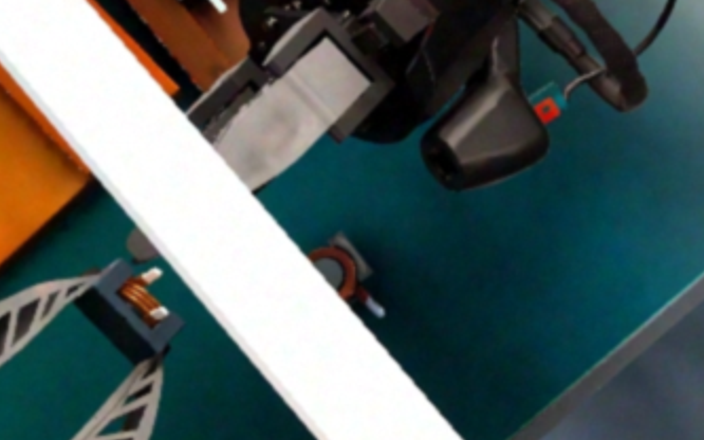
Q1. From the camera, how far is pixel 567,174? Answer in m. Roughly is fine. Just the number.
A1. 1.9

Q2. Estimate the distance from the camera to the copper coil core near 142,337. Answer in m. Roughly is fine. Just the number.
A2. 1.7

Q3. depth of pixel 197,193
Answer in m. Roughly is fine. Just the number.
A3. 1.1

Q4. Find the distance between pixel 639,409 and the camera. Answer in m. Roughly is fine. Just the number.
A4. 2.7

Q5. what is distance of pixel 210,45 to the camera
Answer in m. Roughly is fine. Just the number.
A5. 1.9

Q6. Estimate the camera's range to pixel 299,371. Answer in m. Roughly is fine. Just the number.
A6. 1.1

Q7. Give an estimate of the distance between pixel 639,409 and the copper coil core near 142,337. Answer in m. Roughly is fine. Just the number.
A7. 1.0

